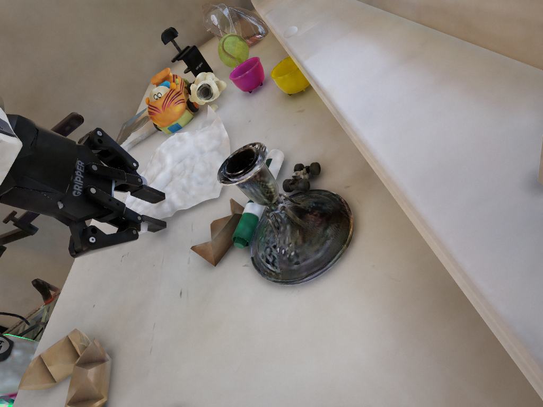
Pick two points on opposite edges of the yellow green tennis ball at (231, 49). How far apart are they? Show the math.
True size ≈ 6.3 cm
Endpoints: (220, 58), (245, 40)
Size in pixels = √((245 - 220)² + (58 - 40)²) = 31 px
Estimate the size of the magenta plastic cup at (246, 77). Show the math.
True size ≈ 5.5 cm
Endpoints: (235, 85), (262, 67)
Size in pixels = √((262 - 235)² + (85 - 67)²) = 32 px
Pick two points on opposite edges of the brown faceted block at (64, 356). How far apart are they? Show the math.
True size ≈ 7.5 cm
Endpoints: (20, 389), (89, 339)
Size in pixels = √((89 - 20)² + (389 - 339)²) = 85 px
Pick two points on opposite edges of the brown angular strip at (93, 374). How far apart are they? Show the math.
True size ≈ 3.2 cm
Endpoints: (72, 370), (109, 378)
Size in pixels = √((109 - 72)² + (378 - 370)²) = 38 px
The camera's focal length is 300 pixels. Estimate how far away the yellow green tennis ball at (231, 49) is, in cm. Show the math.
Distance from the camera = focal length · true size / size in pixels = 300 · 6.3 / 31 = 61.0 cm
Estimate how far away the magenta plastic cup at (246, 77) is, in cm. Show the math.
Distance from the camera = focal length · true size / size in pixels = 300 · 5.5 / 32 = 51.6 cm
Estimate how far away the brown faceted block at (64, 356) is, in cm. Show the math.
Distance from the camera = focal length · true size / size in pixels = 300 · 7.5 / 85 = 26.5 cm
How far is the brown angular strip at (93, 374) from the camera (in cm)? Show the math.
Distance from the camera = focal length · true size / size in pixels = 300 · 3.2 / 38 = 25.3 cm
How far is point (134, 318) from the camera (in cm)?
29.4
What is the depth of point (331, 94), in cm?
23.1
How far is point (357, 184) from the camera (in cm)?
26.0
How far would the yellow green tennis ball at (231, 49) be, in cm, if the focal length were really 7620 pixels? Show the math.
Distance from the camera = focal length · true size / size in pixels = 7620 · 6.3 / 31 = 1548.6 cm
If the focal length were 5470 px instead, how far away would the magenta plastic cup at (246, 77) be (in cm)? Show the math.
Distance from the camera = focal length · true size / size in pixels = 5470 · 5.5 / 32 = 940.2 cm
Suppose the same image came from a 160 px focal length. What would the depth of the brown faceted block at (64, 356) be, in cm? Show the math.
Distance from the camera = focal length · true size / size in pixels = 160 · 7.5 / 85 = 14.1 cm
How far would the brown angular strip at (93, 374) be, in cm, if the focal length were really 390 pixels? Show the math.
Distance from the camera = focal length · true size / size in pixels = 390 · 3.2 / 38 = 32.8 cm
